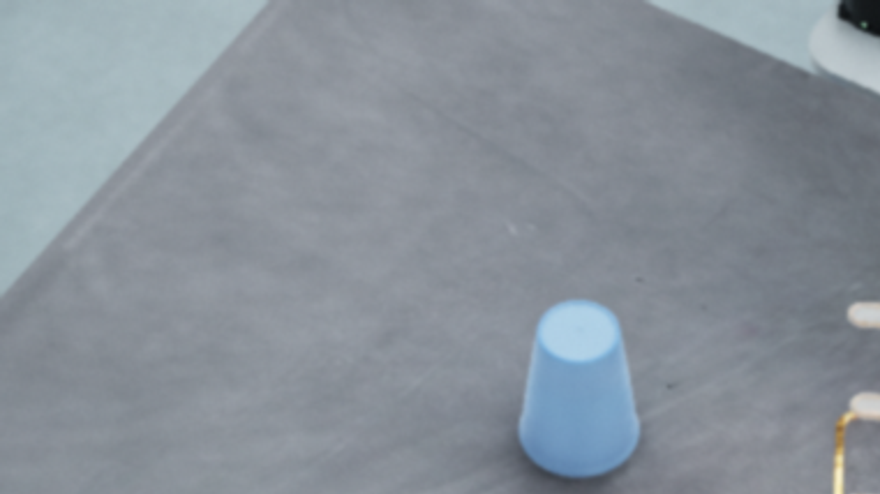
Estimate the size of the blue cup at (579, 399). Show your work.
True span ~ 12.7 cm
Endpoints: (579, 300), (579, 477)
Span in pixels = 477 - 300 = 177 px
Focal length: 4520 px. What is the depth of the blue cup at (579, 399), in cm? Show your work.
Depth = focal length * true span / span in pixels = 4520 * 12.7 / 177 = 324.3 cm
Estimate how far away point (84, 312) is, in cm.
321.1
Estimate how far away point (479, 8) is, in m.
3.400
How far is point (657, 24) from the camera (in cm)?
338.9
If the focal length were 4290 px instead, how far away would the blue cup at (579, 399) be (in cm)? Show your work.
Depth = focal length * true span / span in pixels = 4290 * 12.7 / 177 = 307.8 cm
